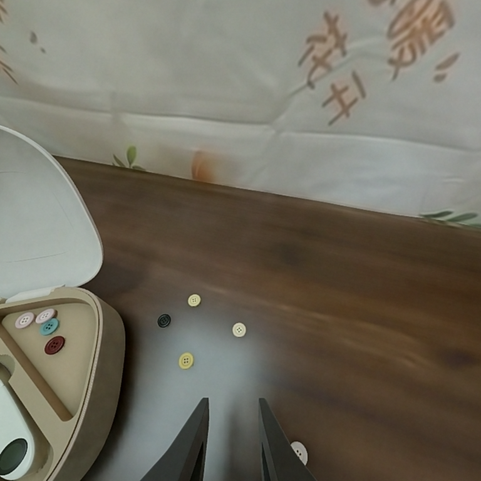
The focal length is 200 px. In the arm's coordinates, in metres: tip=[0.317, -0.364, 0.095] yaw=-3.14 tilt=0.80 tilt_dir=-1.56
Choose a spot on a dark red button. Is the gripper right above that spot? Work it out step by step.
Dark red button: pixel (59, 341)
Where the gripper would land: (236, 405)
Gap right in the picture ≈ -0.116 m
Gap up in the picture ≈ 0.033 m
Picture right, in the arm's axes = (cos(yaw), sin(yaw)) = (cos(-3.14), sin(-3.14)) = (-1.000, -0.002)
Picture up, in the arm's axes = (-sin(yaw), cos(yaw)) = (0.002, -1.000)
Move = gap right * picture right + gap up * picture up = -0.116 * (-1.000, -0.002) + 0.033 * (0.002, -1.000) = (0.116, -0.033) m
Goal = tip + move = (0.317, -0.364) + (0.116, -0.033) = (0.433, -0.397) m
Length of the move = sqrt(0.116^2 + (-0.033)^2) = 0.121 m
Lined up (within 0.02 m)? 0.121 >= 0.02, so no
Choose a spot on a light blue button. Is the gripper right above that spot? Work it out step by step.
Light blue button: pixel (54, 322)
Where the gripper would land: (236, 405)
Gap right in the picture ≈ -0.125 m
Gap up in the picture ≈ 0.045 m
Picture right, in the arm's axes = (cos(yaw), sin(yaw)) = (cos(-3.14), sin(-3.14)) = (-1.000, -0.002)
Picture up, in the arm's axes = (-sin(yaw), cos(yaw)) = (0.002, -1.000)
Move = gap right * picture right + gap up * picture up = -0.125 * (-1.000, -0.002) + 0.045 * (0.002, -1.000) = (0.125, -0.045) m
Goal = tip + move = (0.317, -0.364) + (0.125, -0.045) = (0.442, -0.409) m
Length of the move = sqrt(0.125^2 + (-0.045)^2) = 0.133 m
Lined up (within 0.02 m)? 0.133 >= 0.02, so no
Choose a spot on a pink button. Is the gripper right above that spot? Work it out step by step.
Pink button: pixel (22, 322)
Where the gripper would land: (236, 405)
Gap right in the picture ≈ -0.149 m
Gap up in the picture ≈ 0.045 m
Picture right, in the arm's axes = (cos(yaw), sin(yaw)) = (cos(-3.14), sin(-3.14)) = (-1.000, -0.002)
Picture up, in the arm's axes = (-sin(yaw), cos(yaw)) = (0.002, -1.000)
Move = gap right * picture right + gap up * picture up = -0.149 * (-1.000, -0.002) + 0.045 * (0.002, -1.000) = (0.149, -0.045) m
Goal = tip + move = (0.317, -0.364) + (0.149, -0.045) = (0.466, -0.409) m
Length of the move = sqrt(0.149^2 + (-0.045)^2) = 0.156 m
Lined up (within 0.02 m)? 0.156 >= 0.02, so no
